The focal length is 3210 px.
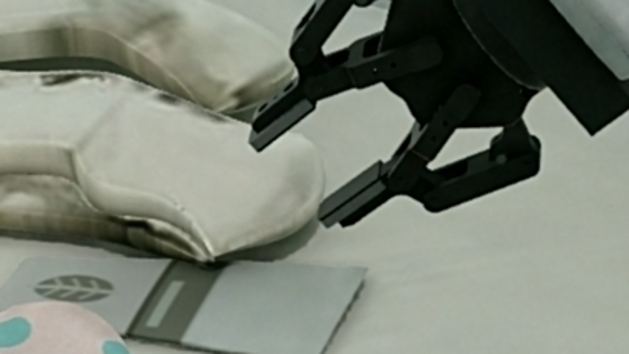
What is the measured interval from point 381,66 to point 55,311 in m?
0.290

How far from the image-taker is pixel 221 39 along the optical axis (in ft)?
7.106

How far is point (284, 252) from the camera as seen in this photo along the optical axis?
1.956 metres

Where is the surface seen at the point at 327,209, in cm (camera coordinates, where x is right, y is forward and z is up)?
(0.6, 152.1, -1.5)

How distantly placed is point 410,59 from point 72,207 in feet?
1.743

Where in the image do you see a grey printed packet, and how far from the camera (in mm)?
(180, 293), 1880 mm

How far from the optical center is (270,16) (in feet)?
7.848

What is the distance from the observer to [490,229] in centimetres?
199.7

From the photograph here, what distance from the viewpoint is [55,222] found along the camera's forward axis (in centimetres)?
195.7

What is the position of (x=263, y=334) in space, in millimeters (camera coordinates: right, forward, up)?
(-29, 1835, -90)

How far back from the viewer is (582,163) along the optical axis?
6.941 ft

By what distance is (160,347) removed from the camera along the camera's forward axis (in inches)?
72.33

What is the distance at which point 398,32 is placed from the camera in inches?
58.05
